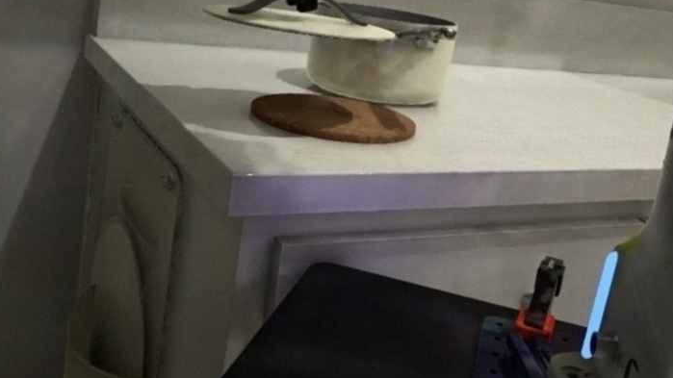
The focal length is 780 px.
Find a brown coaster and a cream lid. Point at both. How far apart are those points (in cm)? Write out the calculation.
Brown coaster: at (341, 127), depth ~ 79.8 cm
Cream lid: at (280, 18), depth ~ 78.4 cm
Offset in the image plane ~ 12.6 cm
Depth offset = 79.8 - 78.4 = 1.4 cm
Distance = sqrt(offset in the image plane**2 + depth offset**2) = sqrt(12.6**2 + 1.4**2) = 12.7 cm
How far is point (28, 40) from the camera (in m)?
1.17
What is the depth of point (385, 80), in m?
0.97
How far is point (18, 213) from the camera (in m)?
1.22
